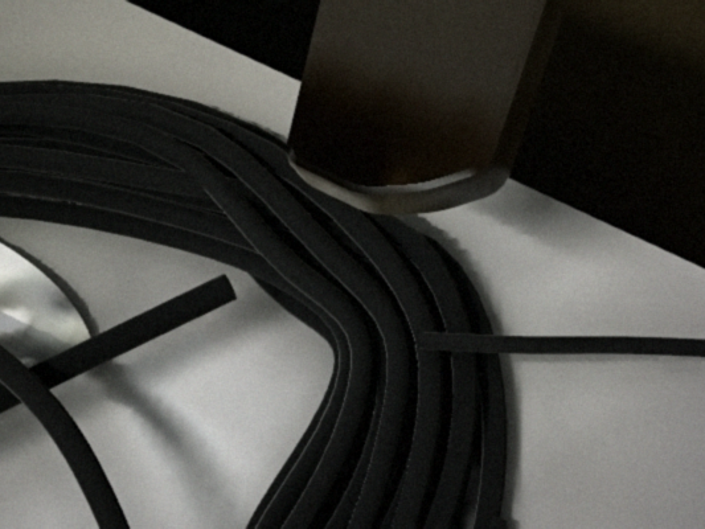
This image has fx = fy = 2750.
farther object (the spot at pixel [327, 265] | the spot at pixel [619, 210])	The spot at pixel [619, 210].
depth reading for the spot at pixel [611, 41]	143.9cm.
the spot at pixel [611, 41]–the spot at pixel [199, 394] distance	85.4cm.
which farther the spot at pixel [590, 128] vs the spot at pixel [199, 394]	The spot at pixel [590, 128].
